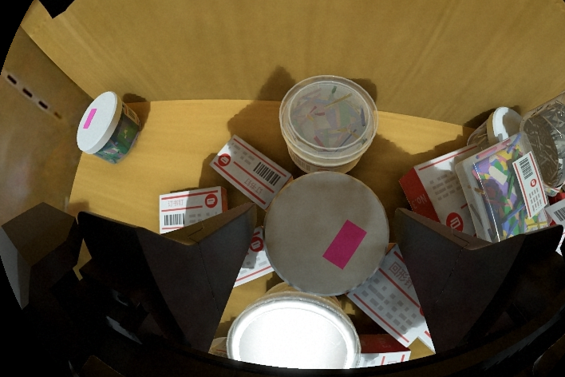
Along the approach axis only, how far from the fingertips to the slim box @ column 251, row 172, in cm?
3.2 cm.
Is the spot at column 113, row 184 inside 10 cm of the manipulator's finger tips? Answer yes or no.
No.
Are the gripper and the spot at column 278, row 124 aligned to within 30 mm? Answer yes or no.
No.
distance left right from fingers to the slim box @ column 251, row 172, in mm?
Left: 46 mm.
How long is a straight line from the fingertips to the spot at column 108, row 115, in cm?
18.2 cm.
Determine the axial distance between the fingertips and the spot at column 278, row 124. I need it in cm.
6.6 cm.
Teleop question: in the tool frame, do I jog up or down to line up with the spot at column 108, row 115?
Up.
